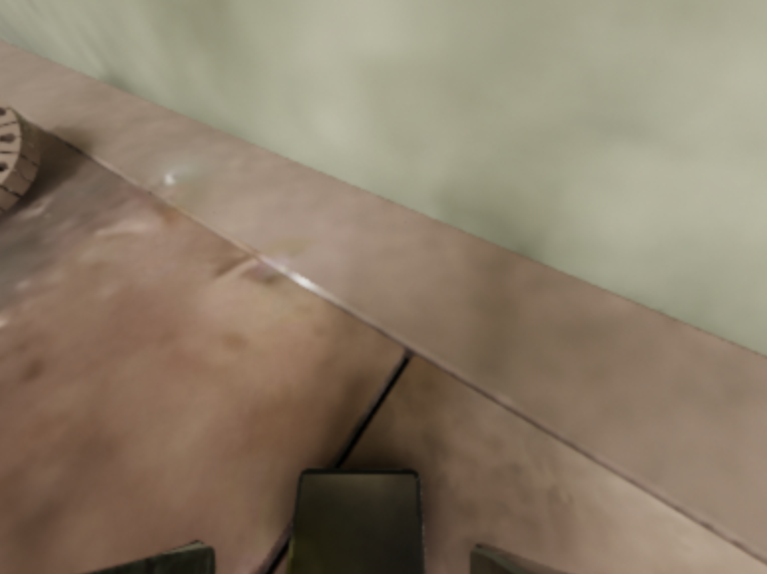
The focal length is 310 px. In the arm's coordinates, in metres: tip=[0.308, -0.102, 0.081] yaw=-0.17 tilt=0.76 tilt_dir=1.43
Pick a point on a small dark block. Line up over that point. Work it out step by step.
Small dark block: at (355, 541)
Where the gripper would land: (345, 534)
Error right in the picture ≈ 0.003 m
Error up in the picture ≈ -0.002 m
Picture right, in the arm's axes = (cos(yaw), sin(yaw)) = (cos(-0.17), sin(-0.17)) = (0.986, -0.169)
Picture up, in the arm's axes = (-sin(yaw), cos(yaw)) = (0.169, 0.986)
Move = error right · picture right + error up · picture up = 0.003 · (0.986, -0.169) + (-0.002) · (0.169, 0.986) = (0.003, -0.002) m
Goal = tip + move = (0.308, -0.102) + (0.003, -0.002) = (0.311, -0.104) m
Distance to move = √(0.003² + (-0.002)²) = 0.004 m
Lined up before moving (within 0.02 m)? 0.004 < 0.02, so yes
